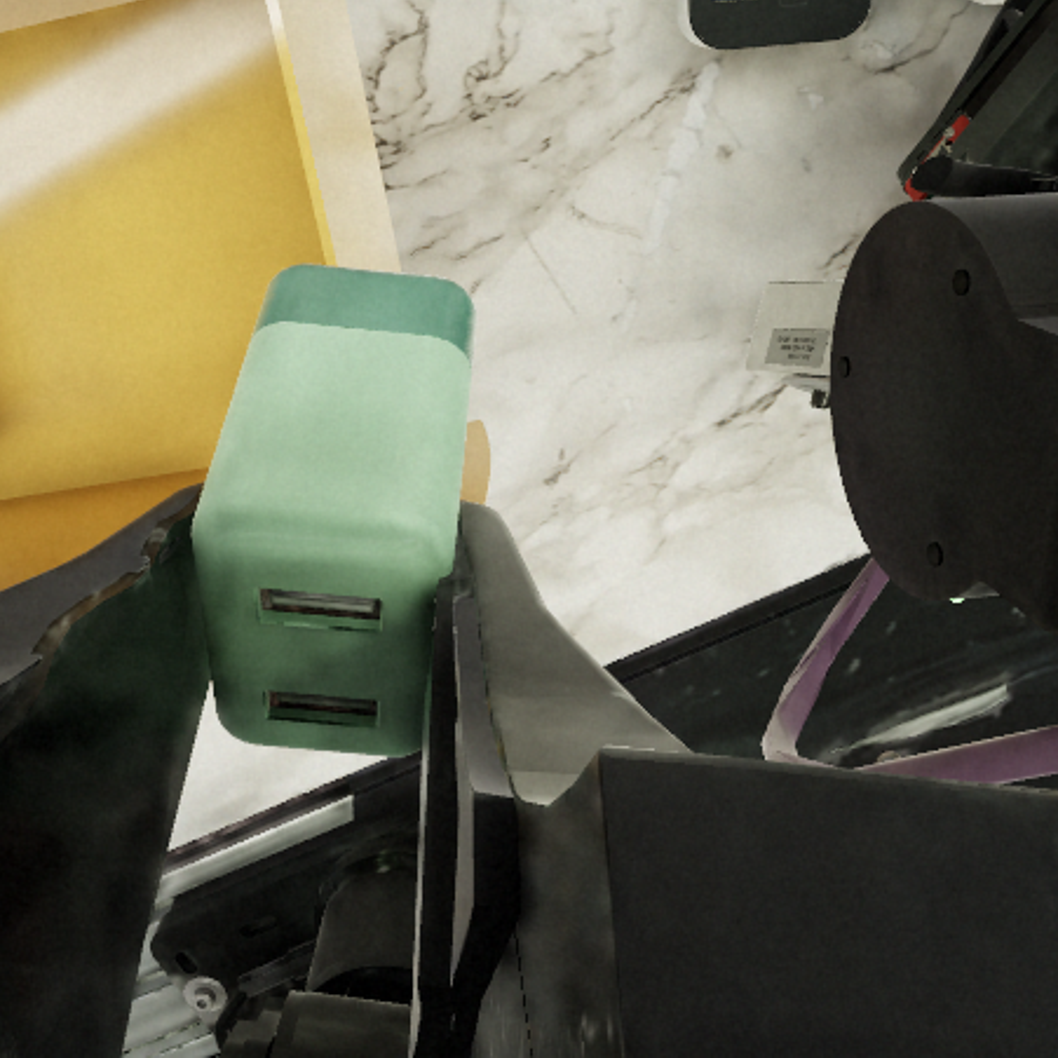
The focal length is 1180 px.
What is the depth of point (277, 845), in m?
0.461
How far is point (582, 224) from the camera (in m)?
0.371
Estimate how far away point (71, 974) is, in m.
0.099
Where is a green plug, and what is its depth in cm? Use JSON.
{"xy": [294, 524], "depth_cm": 11.5}
